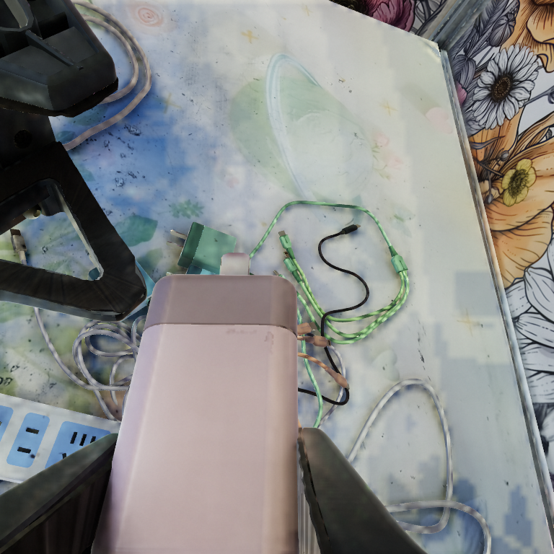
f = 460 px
straight-line distance pixel <190, 164> to the green charging cable at <398, 260> (millimeters):
255
pixel <63, 431> distance from lens (millimeters):
322
pixel <423, 188> camera distance (millimeters):
621
depth reading for the green charging cable at <398, 260> (millimeters):
531
viewer distance to the round socket cord at <104, 124> (millimeters):
460
which nearer the power strip cord at <449, 478> vs the gray charging cable at <84, 370>:
gray charging cable
the power strip cord at <449, 478> distance from pixel <313, 205> (millimeters):
315
